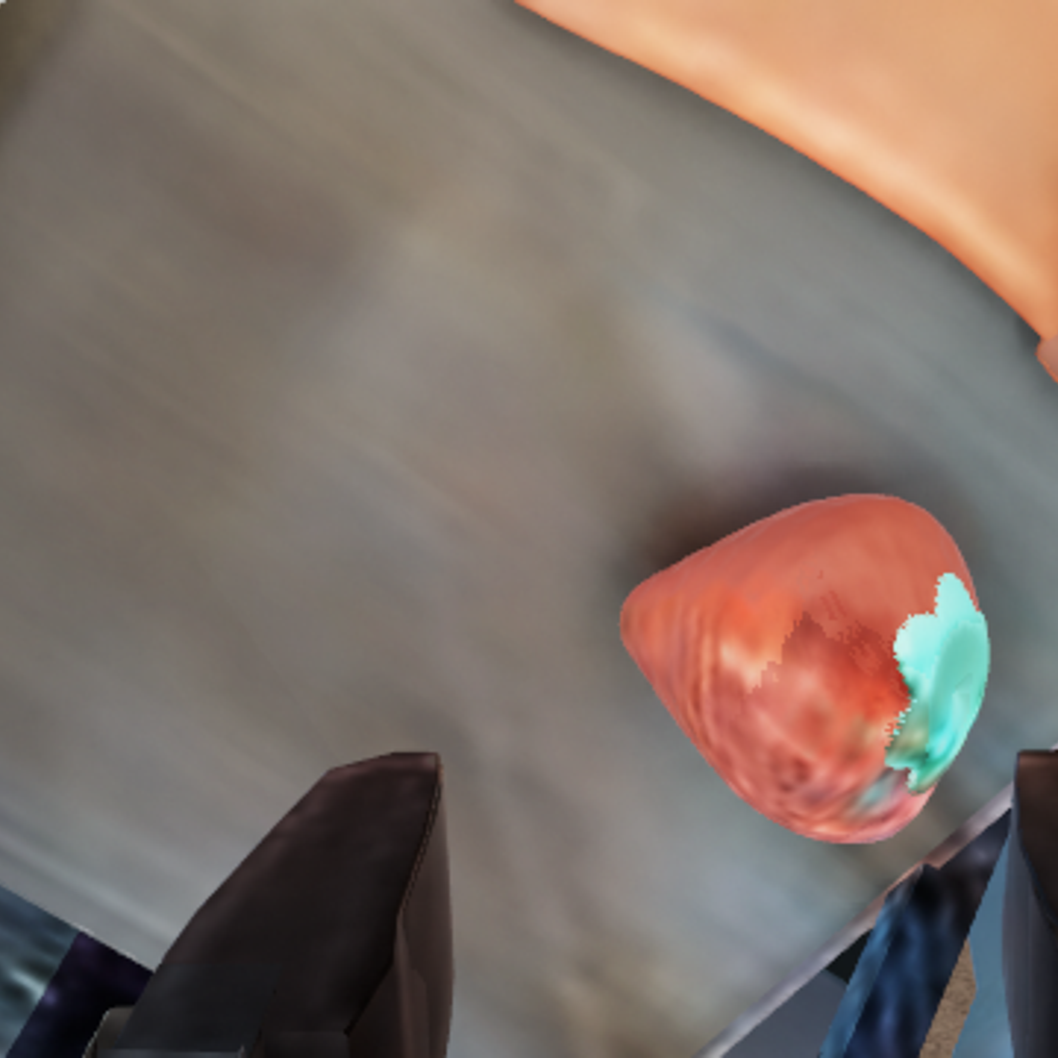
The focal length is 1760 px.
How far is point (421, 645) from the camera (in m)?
0.238
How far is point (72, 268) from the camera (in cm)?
21.3
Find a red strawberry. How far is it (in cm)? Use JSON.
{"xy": [827, 739], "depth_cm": 19.3}
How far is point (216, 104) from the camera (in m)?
0.201
